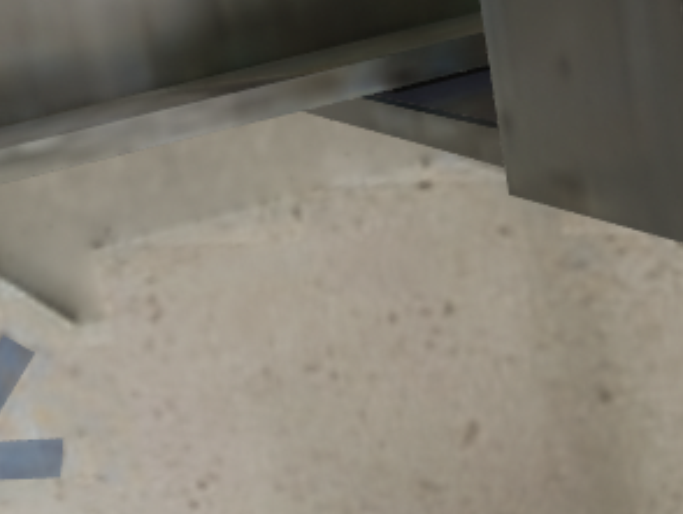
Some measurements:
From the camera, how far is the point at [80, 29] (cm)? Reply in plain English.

The depth of the point at [80, 29] is 71.6cm.

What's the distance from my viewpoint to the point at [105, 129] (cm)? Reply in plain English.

Looking through the camera, the point at [105, 129] is about 64.4cm away.

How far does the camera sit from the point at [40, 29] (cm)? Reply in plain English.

The camera sees the point at [40, 29] at a depth of 70.7cm.

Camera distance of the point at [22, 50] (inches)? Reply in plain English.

From the lens, the point at [22, 50] is about 27.8in away.

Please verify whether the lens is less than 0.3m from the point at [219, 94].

No.

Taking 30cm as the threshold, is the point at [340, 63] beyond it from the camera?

Yes.

